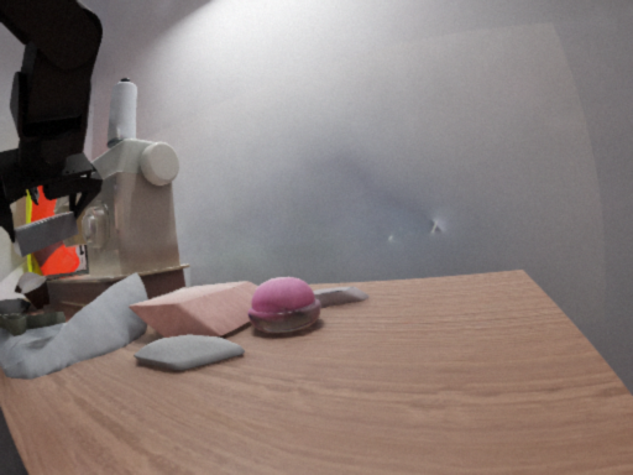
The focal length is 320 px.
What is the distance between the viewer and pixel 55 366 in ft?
0.600

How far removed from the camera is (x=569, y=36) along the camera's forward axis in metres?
0.420

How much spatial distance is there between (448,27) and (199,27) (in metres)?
0.705

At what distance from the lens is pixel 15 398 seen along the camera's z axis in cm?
12.6

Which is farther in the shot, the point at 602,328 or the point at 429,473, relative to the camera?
the point at 602,328

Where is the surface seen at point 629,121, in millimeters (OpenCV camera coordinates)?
(605, -223, 388)

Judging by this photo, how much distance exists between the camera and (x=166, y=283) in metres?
0.476

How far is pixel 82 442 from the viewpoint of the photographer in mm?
100

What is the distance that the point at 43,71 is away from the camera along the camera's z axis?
16.7 centimetres

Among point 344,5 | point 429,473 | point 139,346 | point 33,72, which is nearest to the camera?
point 429,473

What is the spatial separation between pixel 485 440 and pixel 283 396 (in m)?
0.101

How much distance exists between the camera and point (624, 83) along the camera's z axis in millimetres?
380

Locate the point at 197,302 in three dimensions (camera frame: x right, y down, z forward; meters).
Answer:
(-0.113, 0.061, 0.289)

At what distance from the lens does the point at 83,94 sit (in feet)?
0.708

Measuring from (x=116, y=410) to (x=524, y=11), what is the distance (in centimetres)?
83.4

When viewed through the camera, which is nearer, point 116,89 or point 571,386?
point 571,386

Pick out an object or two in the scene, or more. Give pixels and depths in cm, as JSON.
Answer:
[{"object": "pink round pincushion", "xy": [270, 316], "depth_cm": 26.3}, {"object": "white thread cone", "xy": [120, 121], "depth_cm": 43.1}, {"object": "grey box", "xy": [35, 235], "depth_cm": 26.5}, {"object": "grey offcut", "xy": [218, 348], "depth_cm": 21.9}, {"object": "olive green garment", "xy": [19, 323], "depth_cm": 22.6}]

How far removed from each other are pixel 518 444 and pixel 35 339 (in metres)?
0.356
